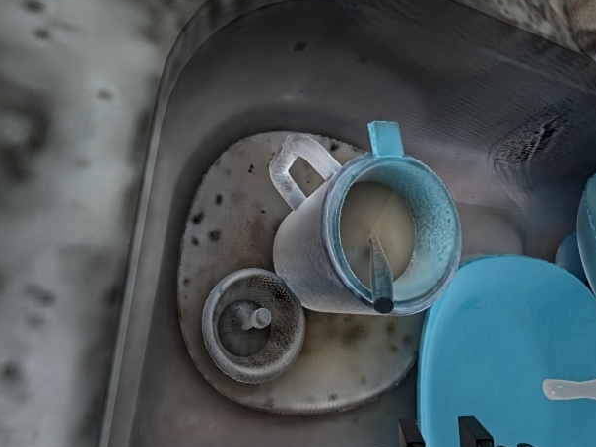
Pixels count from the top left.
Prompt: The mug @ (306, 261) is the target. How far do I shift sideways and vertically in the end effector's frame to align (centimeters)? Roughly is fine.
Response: Shift 6cm left and 8cm up.

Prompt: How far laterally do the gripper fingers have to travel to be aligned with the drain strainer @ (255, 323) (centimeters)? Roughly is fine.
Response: Around 9cm left.

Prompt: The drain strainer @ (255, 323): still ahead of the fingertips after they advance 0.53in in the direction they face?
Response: Yes

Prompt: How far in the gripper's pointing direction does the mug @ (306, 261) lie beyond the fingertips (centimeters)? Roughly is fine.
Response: I'd say 1cm.

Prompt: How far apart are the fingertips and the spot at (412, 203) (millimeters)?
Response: About 118mm straight-line.

